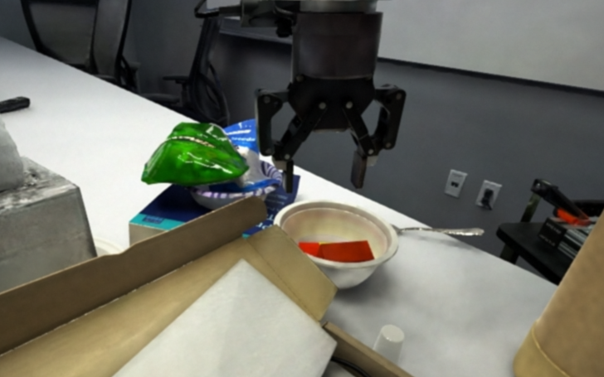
(1) How far does the green chips bag seen at (188, 158) lie from the point of view of this shot, in centimetres? Tell me briefly.
Solution: 45.1 centimetres, roughly.
(2) How much distance separates the camera from the chair seen at (119, 72), in centimetres? Tell me briefly.
Solution: About 191.8 centimetres from the camera.
(3) Next: the point at (12, 249) or the point at (153, 122), which is closer to the camera? Answer in a sentence.
Solution: The point at (12, 249) is closer to the camera.
(4) So how far away from us is the point at (56, 75) in this picture, in centimetres? Tell me briefly.
Solution: Roughly 143.9 centimetres.
(5) What's the straight distance from the chair seen at (119, 72) over to the green chips bag seen at (188, 158), in centimetres? Tell me briefly.
Solution: Best guess: 179.4 centimetres.
(6) Need depth of the point at (264, 275) from the camera. (Unit: centimetres) Answer in a sentence.
Solution: The camera is 33.4 centimetres from the point at (264, 275).
